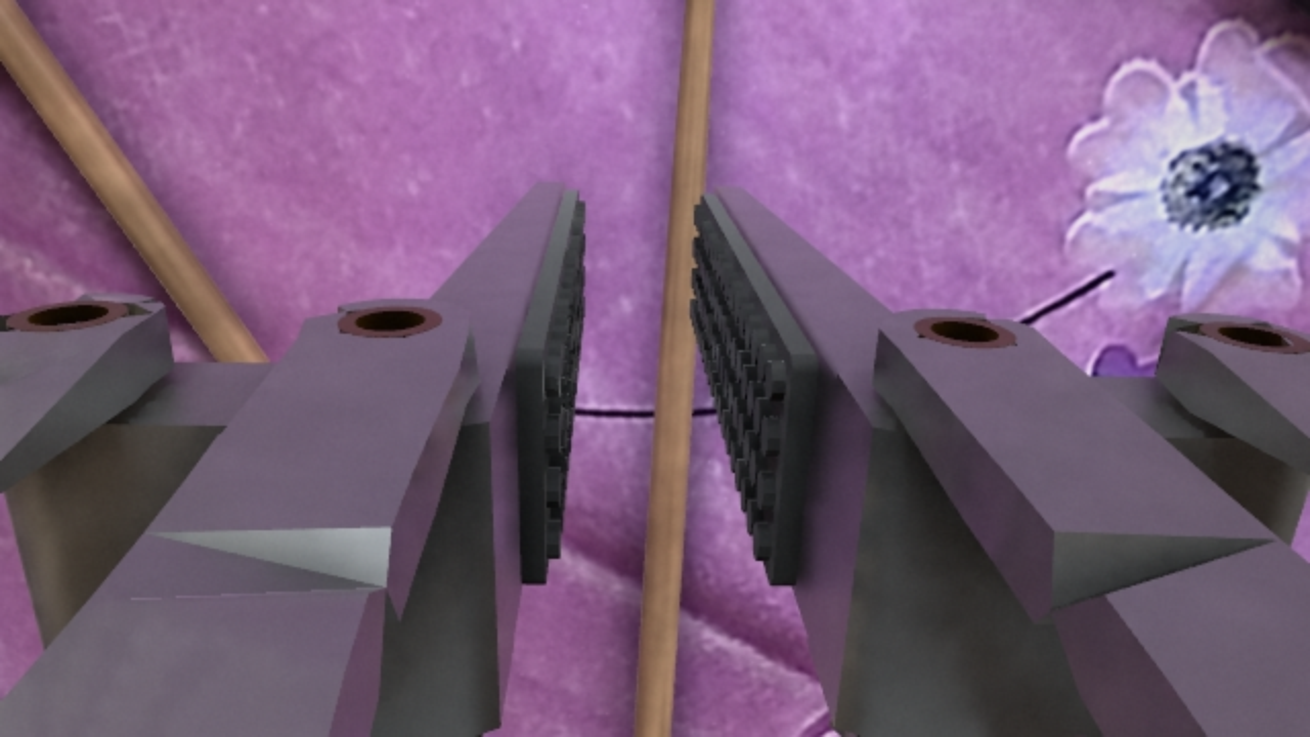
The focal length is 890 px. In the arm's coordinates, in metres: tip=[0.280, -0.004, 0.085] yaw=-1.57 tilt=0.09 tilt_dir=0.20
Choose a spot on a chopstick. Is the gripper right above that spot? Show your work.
Chopstick: at (37, 78)
Where the gripper would land: (636, 234)
Gap right in the image ≈ -0.100 m
Gap up in the image ≈ 0.025 m
Image right, in the arm's axes = (cos(yaw), sin(yaw)) = (cos(-1.57), sin(-1.57)) = (0.001, -1.000)
Image up, in the arm's axes = (-sin(yaw), cos(yaw)) = (1.000, 0.001)
Move = gap right × image right + gap up × image up = -0.100 × (0.001, -1.000) + 0.025 × (1.000, 0.001) = (0.025, 0.100) m
Goal = tip + move = (0.280, -0.004) + (0.025, 0.100) = (0.305, 0.096) m
Length of the move = √(0.025² + 0.100²) = 0.103 m
Lined up (within 0.02 m)? 0.103 ≥ 0.02, so no
